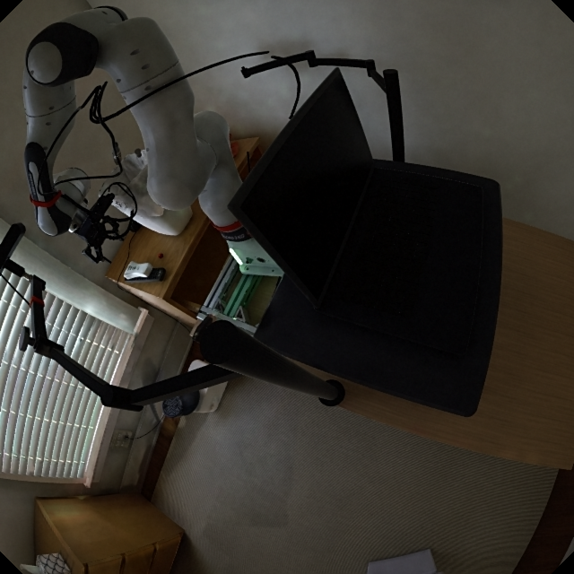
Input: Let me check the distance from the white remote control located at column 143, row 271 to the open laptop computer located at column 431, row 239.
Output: approximately 849 mm
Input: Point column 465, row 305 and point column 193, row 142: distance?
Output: approximately 511 mm
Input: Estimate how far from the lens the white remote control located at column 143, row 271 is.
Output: approximately 827 mm
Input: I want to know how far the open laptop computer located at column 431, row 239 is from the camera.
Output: approximately 413 mm
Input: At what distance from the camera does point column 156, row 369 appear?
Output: approximately 1400 mm
